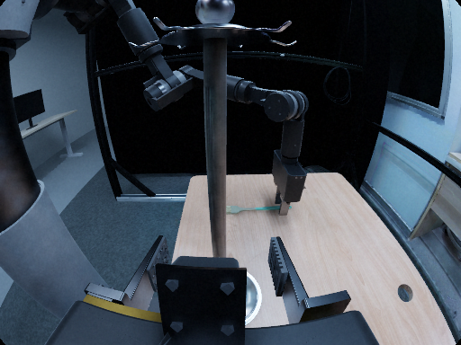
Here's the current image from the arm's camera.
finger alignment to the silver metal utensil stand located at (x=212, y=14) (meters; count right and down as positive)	0.00, -0.17
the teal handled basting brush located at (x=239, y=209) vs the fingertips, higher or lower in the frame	higher
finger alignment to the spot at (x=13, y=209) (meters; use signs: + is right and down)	-0.30, 0.00
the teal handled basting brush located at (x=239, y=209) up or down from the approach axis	down
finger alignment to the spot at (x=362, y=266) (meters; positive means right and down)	0.31, 0.21
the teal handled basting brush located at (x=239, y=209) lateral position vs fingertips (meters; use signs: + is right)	0.03
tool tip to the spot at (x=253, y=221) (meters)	0.37
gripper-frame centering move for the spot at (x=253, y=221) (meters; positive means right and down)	0.07, 0.17
